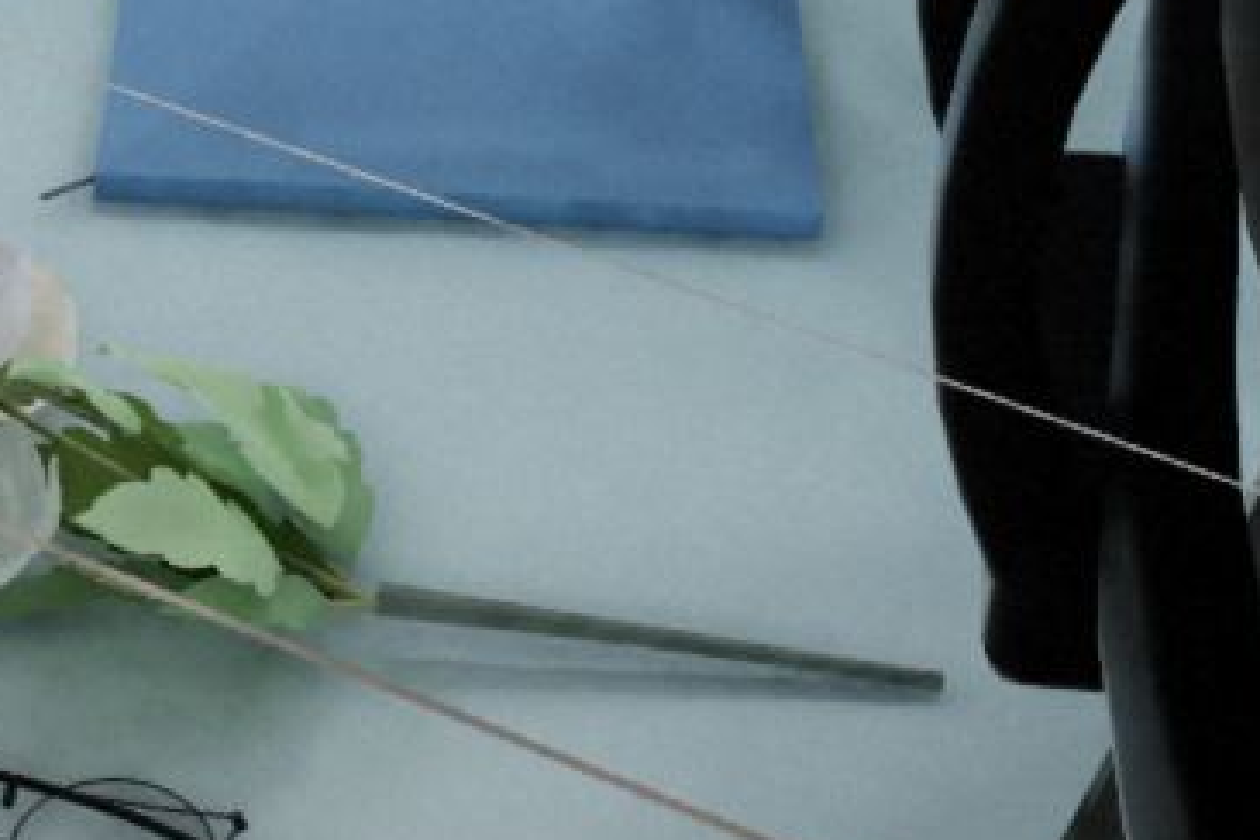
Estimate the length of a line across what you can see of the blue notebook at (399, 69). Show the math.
True size ≈ 21.1 cm
Opposite edges: (113, 53), (808, 92)
Size in the image = √((808 - 113)² + (92 - 53)²) = 696 px
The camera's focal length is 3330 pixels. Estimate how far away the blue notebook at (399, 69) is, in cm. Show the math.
Distance from the camera = focal length × true size / size in the image = 3330 × 21.1 / 696 = 101.0 cm
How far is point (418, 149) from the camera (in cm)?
97.6
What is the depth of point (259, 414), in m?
0.834
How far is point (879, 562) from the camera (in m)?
0.866
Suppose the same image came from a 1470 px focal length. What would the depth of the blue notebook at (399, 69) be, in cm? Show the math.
Distance from the camera = focal length × true size / size in the image = 1470 × 21.1 / 696 = 44.6 cm
